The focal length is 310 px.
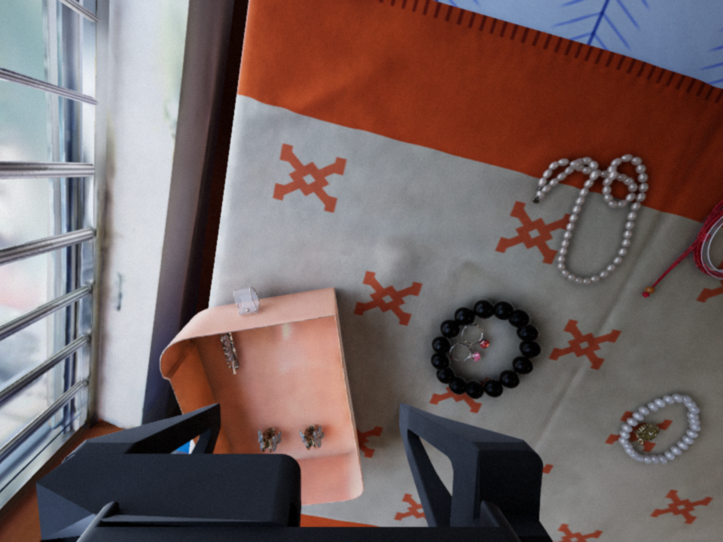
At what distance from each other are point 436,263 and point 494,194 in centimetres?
6.5

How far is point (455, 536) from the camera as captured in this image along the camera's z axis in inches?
2.80

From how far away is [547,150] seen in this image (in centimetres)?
24.1

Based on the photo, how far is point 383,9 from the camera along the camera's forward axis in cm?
19.9

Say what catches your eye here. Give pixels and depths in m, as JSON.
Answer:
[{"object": "white pearl bracelet", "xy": [683, 445], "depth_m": 0.340}, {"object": "red cord bead bracelet", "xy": [703, 231], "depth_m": 0.270}, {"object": "pearl necklace", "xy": [591, 170], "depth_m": 0.244}, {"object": "black bead bracelet", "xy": [520, 317], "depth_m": 0.265}]

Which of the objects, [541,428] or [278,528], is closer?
[278,528]

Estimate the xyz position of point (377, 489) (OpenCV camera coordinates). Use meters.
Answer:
(0.012, 0.230, 0.328)

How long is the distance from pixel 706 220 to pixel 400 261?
0.739ft

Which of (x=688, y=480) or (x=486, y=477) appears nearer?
(x=486, y=477)

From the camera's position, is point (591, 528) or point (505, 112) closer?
point (505, 112)

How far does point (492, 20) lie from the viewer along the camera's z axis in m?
0.210

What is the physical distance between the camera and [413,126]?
223 mm

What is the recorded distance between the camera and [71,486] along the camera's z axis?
0.233 feet

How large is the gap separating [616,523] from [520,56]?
47.4 cm

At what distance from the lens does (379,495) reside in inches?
13.03

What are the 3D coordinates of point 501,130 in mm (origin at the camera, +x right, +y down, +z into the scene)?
(94, -99, 232)

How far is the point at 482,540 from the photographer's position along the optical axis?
0.071m

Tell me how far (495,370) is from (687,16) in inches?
10.78
